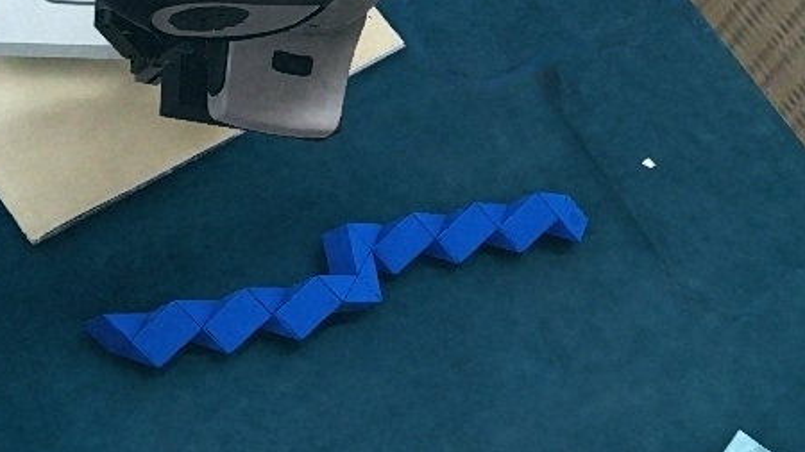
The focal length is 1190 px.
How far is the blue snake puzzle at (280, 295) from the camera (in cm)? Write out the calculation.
Physical size ≈ 29.6 cm
Edge pixels: (117, 353), (566, 196)
Size in pixels = √((566 − 117)² + (353 − 196)²) = 476 px
Depth = focal length × physical size / size in pixels = 1190 × 29.6 / 476 = 74.0 cm
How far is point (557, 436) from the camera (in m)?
0.73
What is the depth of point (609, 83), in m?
0.86
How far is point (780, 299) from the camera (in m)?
0.81
